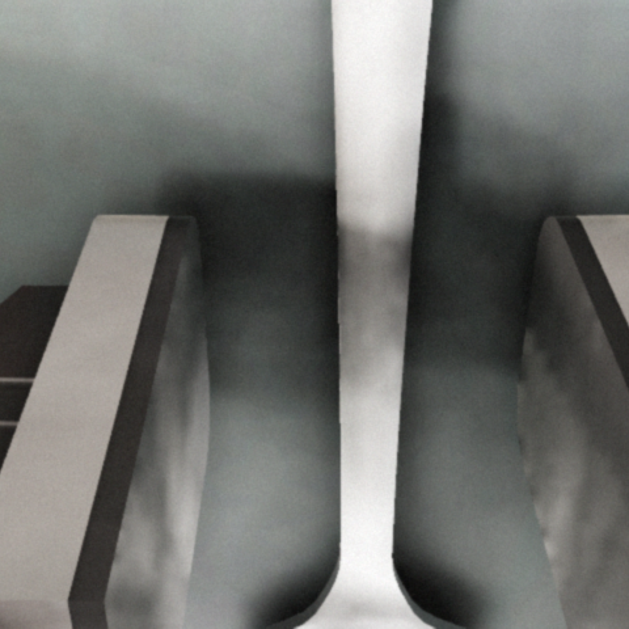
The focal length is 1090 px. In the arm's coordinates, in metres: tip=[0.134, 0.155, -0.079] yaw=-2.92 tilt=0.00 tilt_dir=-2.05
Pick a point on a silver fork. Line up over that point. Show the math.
Silver fork: at (374, 92)
Going straight down, the gripper lands at: (367, 333)
Gap right in the image ≈ 0.000 m
Gap up in the image ≈ 0.019 m
Image right, in the arm's axes = (cos(yaw), sin(yaw)) = (cos(-2.92), sin(-2.92)) = (-0.976, -0.220)
Image up, in the arm's axes = (-sin(yaw), cos(yaw)) = (0.220, -0.976)
Move = gap right * image right + gap up * image up = 0.000 * (-0.976, -0.220) + 0.019 * (0.220, -0.976) = (0.004, -0.019) m
Target = tip + move = (0.134, 0.155) + (0.004, -0.019) = (0.138, 0.136) m
Distance to move = sqrt(0.004^2 + (-0.019)^2) = 0.019 m
Lined up to begin with (within 0.02 m)? 0.019 < 0.02, so yes
